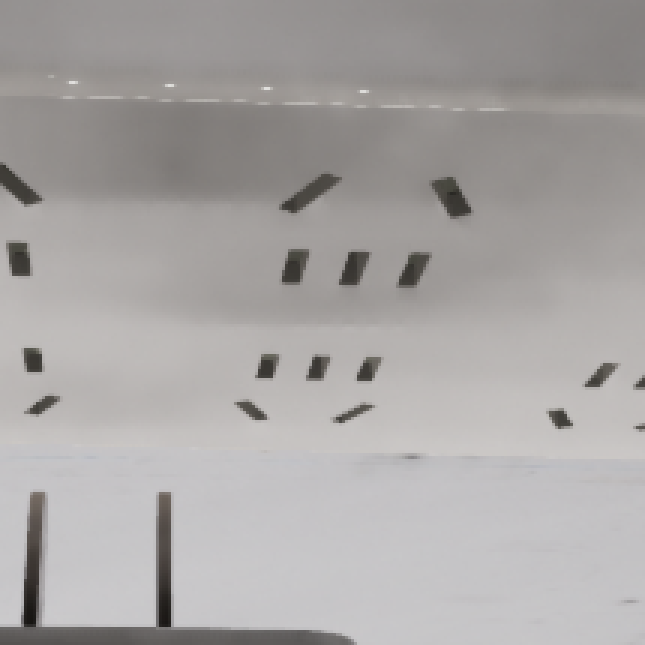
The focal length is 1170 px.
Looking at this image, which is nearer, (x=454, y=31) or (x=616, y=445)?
(x=454, y=31)

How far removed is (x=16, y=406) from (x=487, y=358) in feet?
0.203

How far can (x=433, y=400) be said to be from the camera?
15.9 cm

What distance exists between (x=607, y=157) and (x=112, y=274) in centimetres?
5.1

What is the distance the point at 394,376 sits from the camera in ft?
0.497

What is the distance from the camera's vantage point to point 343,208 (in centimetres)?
11.5

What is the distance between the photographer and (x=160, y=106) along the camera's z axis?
99 mm

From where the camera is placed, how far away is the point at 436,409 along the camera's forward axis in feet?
0.531

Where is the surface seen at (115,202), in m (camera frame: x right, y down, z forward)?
(-0.020, -0.012, 0.112)

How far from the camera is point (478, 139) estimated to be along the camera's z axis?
0.106 metres

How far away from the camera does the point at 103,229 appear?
0.380 ft

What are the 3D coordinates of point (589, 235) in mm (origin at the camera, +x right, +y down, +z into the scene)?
(27, -9, 123)

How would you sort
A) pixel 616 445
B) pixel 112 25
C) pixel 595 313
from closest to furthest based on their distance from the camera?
pixel 112 25 → pixel 595 313 → pixel 616 445

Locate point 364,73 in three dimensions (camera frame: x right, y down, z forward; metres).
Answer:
(0.004, -0.021, 0.099)

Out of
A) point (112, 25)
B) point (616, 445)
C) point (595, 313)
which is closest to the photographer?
point (112, 25)

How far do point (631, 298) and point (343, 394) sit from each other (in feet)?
0.129

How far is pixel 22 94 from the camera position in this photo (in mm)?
96

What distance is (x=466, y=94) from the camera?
0.331 ft

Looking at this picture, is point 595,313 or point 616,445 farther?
point 616,445

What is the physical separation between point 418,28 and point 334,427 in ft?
0.247

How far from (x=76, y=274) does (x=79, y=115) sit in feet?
0.093

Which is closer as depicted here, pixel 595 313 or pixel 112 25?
pixel 112 25

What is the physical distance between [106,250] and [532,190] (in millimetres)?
43
